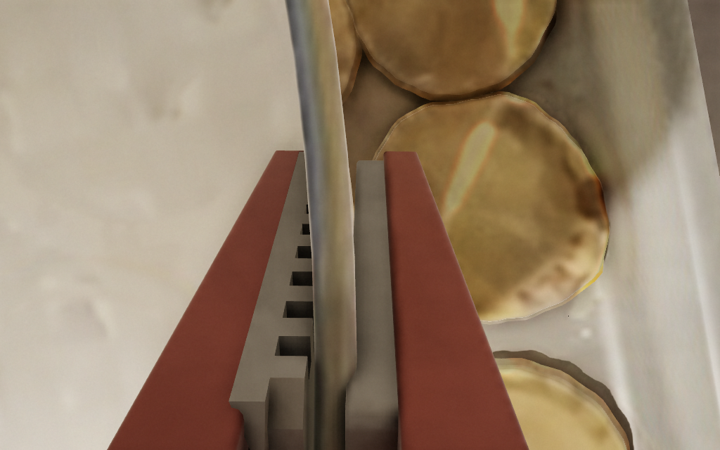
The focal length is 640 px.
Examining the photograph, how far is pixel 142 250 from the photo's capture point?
0.324 feet

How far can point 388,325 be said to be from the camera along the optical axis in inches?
1.69

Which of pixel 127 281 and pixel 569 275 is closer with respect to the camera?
pixel 127 281

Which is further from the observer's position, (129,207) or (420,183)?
(129,207)

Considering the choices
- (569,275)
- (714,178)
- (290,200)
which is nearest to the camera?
(290,200)

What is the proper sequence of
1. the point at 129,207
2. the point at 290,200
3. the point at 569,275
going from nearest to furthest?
the point at 290,200 → the point at 129,207 → the point at 569,275

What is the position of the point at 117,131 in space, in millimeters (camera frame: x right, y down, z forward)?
(-37, -14, 98)

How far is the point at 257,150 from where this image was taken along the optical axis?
0.095 m

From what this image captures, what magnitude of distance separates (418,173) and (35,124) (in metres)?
0.067

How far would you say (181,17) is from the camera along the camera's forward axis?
0.315ft

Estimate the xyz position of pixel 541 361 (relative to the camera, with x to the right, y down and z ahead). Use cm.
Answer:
(4.3, 3.3, 15.2)

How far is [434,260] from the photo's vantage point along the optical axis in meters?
0.050

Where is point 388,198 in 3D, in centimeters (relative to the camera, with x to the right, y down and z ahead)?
(0.3, -0.3, 6.1)

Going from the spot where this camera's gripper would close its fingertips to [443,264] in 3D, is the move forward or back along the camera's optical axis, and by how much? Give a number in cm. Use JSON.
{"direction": "back", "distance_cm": 2.7}

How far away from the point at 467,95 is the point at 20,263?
10.1 cm

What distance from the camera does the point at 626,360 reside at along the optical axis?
0.147m

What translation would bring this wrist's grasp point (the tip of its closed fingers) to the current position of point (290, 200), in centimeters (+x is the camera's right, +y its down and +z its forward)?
(-0.5, -0.3, -1.7)

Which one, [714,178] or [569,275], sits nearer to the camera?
[714,178]

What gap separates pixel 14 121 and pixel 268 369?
0.084m

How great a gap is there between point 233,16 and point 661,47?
8.2cm

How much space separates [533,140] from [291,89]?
71 millimetres

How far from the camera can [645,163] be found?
0.132 m

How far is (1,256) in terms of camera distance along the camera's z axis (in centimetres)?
10.2

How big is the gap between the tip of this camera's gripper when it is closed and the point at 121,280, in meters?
0.043

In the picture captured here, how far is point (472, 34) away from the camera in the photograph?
0.478 ft

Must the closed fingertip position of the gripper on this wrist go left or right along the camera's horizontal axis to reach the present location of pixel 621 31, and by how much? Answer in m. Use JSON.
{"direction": "right", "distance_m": 0.056}
